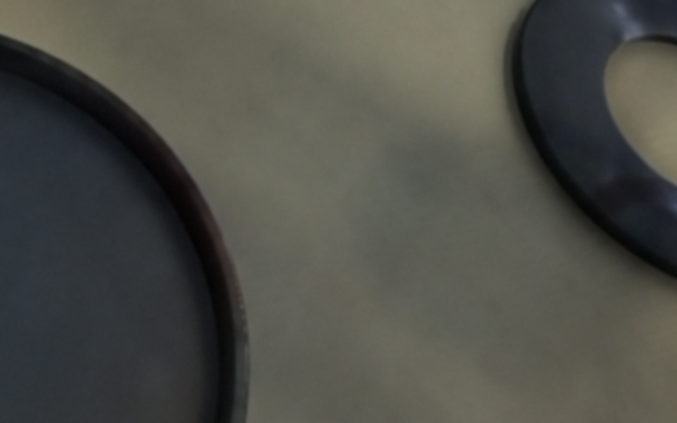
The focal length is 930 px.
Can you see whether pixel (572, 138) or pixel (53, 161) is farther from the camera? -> Pixel (572, 138)
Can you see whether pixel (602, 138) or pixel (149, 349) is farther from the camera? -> Pixel (602, 138)
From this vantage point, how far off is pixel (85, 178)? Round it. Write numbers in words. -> Four inches
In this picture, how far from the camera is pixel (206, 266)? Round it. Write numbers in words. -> Four inches
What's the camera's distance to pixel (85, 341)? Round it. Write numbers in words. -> Four inches
